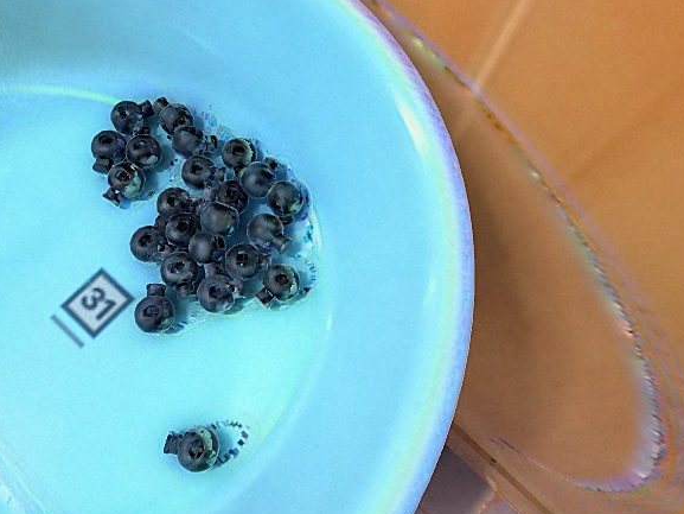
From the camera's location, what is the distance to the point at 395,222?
21.7 centimetres

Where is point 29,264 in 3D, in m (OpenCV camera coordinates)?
(-0.150, 0.003, 0.262)

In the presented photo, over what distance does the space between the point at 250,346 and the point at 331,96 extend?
120mm

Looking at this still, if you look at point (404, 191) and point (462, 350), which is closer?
point (462, 350)

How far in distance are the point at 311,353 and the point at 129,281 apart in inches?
3.69

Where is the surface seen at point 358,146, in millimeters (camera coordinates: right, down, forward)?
(7, -47, 235)

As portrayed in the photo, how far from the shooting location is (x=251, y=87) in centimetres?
26.7

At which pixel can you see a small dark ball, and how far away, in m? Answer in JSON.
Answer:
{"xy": [281, 290], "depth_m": 0.257}

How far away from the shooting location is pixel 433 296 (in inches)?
7.39

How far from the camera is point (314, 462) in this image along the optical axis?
0.662 ft

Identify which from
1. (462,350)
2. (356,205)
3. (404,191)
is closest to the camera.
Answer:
(462,350)

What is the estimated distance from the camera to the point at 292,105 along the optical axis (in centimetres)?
25.8

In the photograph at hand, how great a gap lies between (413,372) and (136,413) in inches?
5.30

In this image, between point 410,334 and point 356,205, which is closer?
point 410,334

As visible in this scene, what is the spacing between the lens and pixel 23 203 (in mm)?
271

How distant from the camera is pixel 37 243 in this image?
0.265 metres

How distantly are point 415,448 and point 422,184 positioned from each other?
90mm

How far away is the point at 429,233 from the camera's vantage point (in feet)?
0.647
